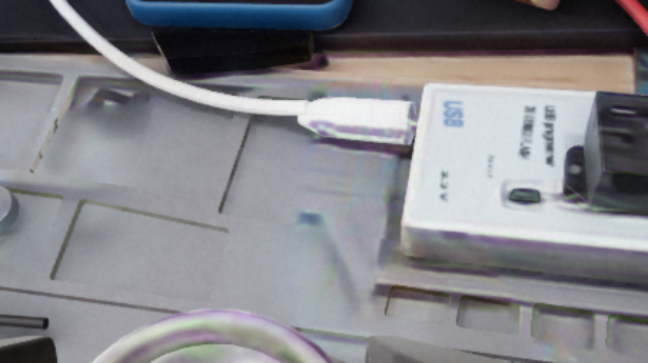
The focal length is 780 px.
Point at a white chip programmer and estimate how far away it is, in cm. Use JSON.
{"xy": [498, 172], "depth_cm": 20.9}
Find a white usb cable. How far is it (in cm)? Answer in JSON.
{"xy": [279, 107], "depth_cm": 24.3}
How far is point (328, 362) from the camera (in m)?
0.07
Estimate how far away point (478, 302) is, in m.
0.21
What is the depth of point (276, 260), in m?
0.23
